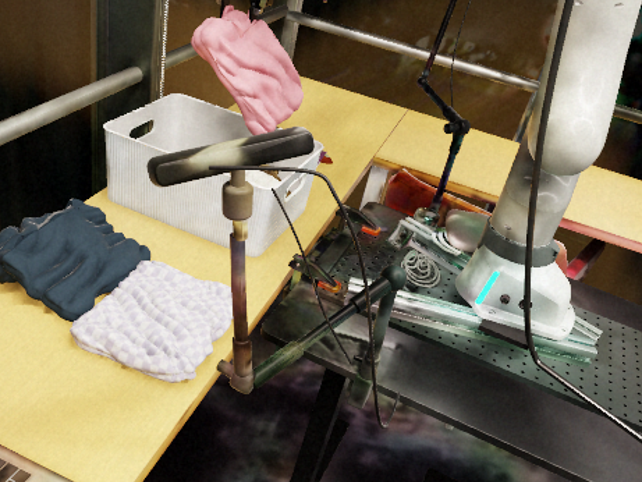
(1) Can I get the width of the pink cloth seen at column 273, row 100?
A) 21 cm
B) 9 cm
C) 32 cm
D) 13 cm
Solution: D) 13 cm
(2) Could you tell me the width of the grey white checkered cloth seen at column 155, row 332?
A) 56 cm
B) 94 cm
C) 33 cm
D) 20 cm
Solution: D) 20 cm
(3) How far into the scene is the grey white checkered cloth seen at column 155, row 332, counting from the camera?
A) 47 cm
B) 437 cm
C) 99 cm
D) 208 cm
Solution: C) 99 cm
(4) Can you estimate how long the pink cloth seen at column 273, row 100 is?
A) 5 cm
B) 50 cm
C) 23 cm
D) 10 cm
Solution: C) 23 cm
